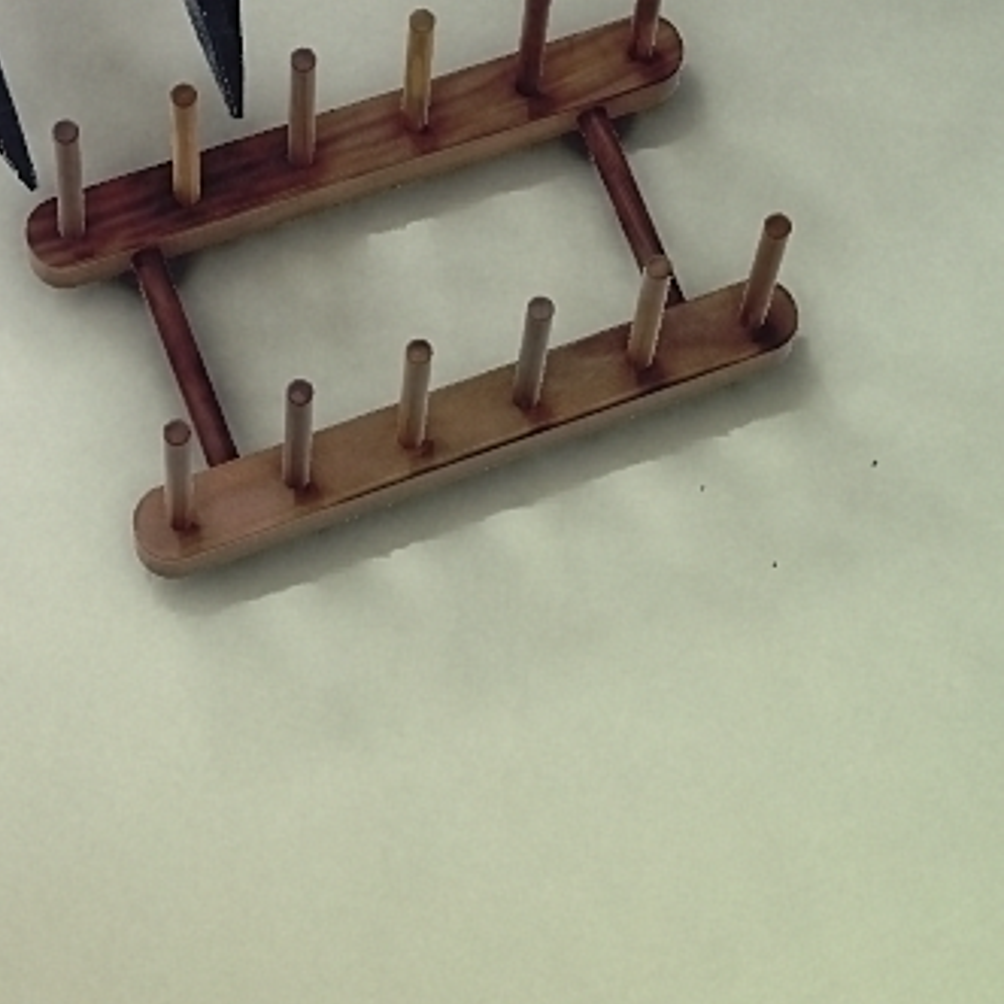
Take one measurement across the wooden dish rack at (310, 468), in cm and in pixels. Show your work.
True size ≈ 12.5 cm
Edges: (359, 100), (489, 467)
Apparent size = sqrt((489 - 359)^2 + (467 - 100)^2) = 389 px
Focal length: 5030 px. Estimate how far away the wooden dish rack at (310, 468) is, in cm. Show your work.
Distance = focal length * true size / apparent size = 5030 * 12.5 / 389 = 161.6 cm
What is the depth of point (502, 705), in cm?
152.5
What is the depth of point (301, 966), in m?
1.50
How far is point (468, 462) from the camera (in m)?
1.54
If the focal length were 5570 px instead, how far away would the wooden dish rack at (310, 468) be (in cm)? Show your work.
Distance = focal length * true size / apparent size = 5570 * 12.5 / 389 = 179.0 cm
